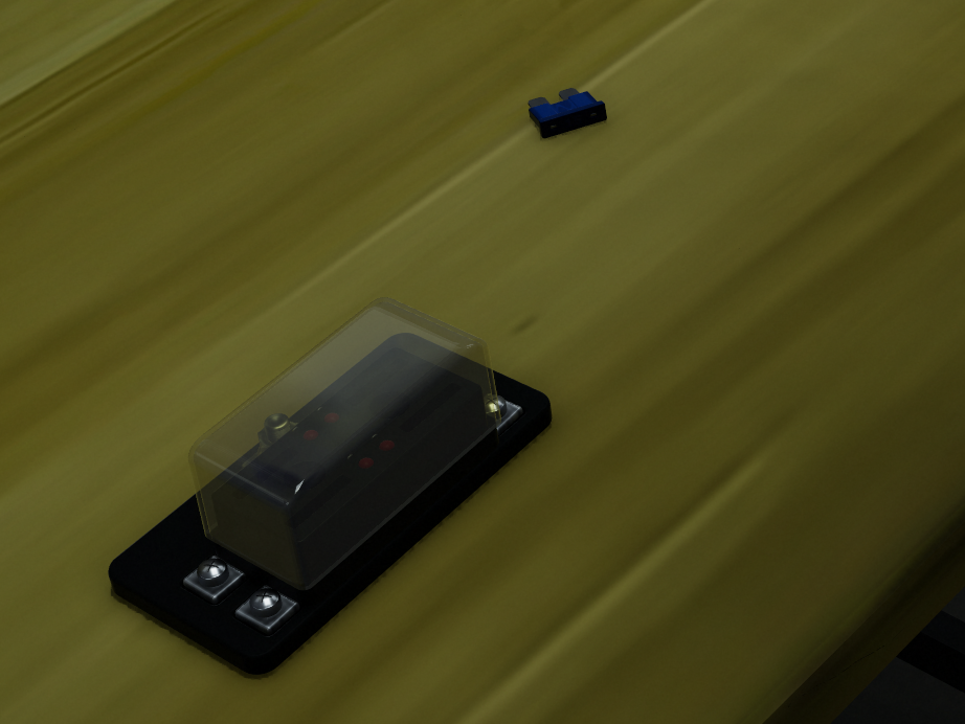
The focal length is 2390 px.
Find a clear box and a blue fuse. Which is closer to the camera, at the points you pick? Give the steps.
Clear box: pixel (435, 376), depth: about 52.5 cm
Blue fuse: pixel (559, 116), depth: about 65.9 cm
Comparison: 52.5 < 65.9
Closer: clear box
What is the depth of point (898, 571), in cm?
51.1
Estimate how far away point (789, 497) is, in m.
0.534
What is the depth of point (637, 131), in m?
0.659
